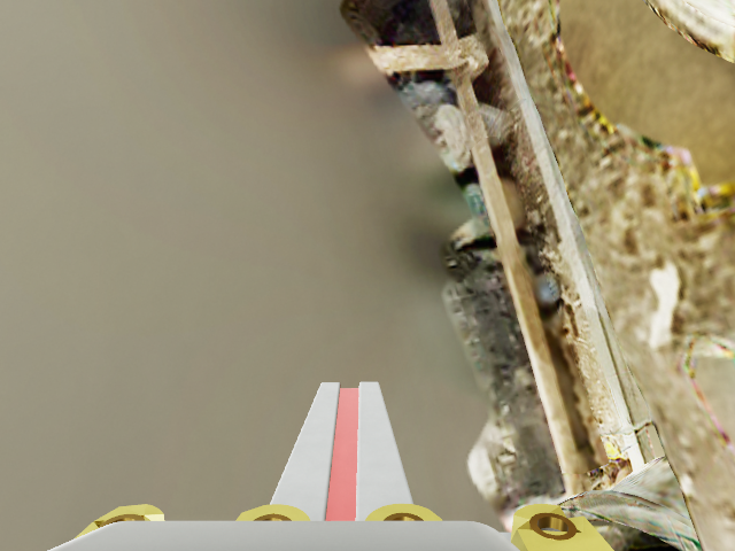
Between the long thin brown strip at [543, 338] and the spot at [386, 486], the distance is 1372 millimeters.
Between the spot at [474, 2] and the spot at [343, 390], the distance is 1526 millimeters.
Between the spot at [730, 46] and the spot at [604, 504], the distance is 501 millimeters.
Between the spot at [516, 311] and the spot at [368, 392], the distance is 1393 millimeters.
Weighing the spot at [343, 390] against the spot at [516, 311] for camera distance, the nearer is the spot at [343, 390].
